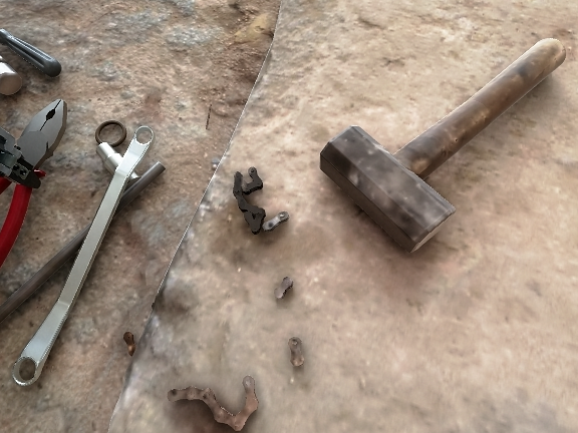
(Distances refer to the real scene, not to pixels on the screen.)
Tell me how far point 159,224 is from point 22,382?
6.97 inches

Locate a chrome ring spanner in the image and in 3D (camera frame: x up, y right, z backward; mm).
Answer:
(63, 304), at (-81, -207, -350)

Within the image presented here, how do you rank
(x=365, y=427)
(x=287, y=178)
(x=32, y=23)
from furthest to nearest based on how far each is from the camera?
(x=32, y=23) > (x=287, y=178) > (x=365, y=427)

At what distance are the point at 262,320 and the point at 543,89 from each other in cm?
34.3

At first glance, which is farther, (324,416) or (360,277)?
(360,277)

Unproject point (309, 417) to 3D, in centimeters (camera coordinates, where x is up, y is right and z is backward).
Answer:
(-14.2, 1.4, -28.5)

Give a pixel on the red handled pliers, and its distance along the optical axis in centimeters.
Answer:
(46, 138), 38.0 centimeters

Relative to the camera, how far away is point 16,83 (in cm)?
41.8

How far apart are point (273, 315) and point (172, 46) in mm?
339

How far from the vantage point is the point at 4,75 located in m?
0.40

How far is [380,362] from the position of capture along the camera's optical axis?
0.30m

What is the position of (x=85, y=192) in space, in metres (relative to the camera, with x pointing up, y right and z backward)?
(0.025, -0.211, -0.395)

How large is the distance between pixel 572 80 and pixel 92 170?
0.48 m

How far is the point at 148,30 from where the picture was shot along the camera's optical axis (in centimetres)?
46.3

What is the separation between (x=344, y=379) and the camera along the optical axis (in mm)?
295

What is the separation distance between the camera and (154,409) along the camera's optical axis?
29.5 cm

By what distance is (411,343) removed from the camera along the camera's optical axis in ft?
1.00

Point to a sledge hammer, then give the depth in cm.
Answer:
(398,176), 31.2 cm

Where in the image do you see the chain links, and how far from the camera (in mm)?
(258,212), 339 mm

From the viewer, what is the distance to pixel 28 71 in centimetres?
43.9

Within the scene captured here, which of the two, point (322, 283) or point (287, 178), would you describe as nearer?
point (322, 283)
